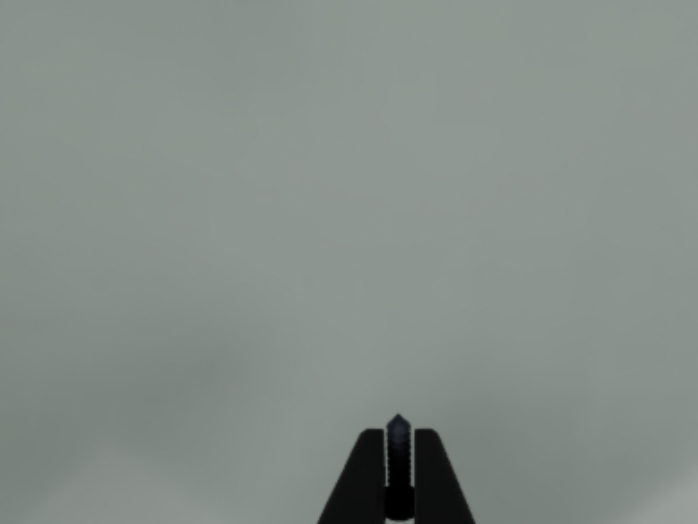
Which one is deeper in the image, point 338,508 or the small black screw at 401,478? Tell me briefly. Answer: The small black screw at 401,478, I'd say.
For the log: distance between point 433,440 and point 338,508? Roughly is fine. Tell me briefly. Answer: Close to 2 cm.
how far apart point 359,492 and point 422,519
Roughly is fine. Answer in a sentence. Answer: I'd say 1 cm.
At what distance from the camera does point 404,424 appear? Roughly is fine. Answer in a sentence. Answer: I'd estimate 11 cm.
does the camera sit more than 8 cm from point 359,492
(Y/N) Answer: Y
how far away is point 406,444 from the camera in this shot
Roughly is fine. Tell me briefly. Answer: Around 11 cm.
